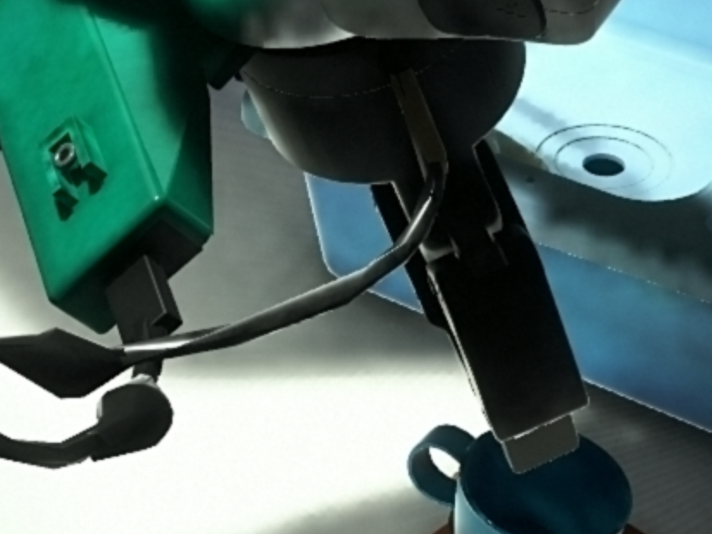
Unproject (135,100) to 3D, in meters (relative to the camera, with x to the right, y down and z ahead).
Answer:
(-0.053, -0.040, 0.532)

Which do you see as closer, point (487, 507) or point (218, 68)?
point (218, 68)

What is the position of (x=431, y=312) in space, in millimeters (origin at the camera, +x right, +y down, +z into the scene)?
(21, 13, 606)

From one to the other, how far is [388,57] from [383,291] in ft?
1.26

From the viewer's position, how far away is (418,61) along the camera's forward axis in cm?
54.7

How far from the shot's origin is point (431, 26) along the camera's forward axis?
1.699 ft

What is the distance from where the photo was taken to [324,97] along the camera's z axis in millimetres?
553

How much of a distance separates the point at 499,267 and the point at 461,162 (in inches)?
1.26

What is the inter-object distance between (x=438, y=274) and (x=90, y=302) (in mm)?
96

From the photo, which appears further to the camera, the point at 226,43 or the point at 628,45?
the point at 628,45

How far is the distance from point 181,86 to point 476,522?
9.23 inches

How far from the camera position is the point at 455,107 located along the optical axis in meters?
0.56

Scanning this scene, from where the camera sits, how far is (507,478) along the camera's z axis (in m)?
0.76

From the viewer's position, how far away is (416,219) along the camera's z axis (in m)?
0.50

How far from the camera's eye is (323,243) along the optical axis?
92.3cm

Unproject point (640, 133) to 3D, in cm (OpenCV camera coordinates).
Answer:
(12.5, -5.9, 97.0)

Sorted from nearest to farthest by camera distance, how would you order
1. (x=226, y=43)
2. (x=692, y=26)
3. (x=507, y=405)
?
1. (x=226, y=43)
2. (x=507, y=405)
3. (x=692, y=26)

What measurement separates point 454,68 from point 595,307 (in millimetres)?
302

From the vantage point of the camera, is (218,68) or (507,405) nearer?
(218,68)

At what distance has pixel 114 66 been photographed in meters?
0.54

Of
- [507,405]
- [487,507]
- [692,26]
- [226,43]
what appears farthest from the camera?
[692,26]

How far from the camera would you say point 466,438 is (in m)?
0.74

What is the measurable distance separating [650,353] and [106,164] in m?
0.37
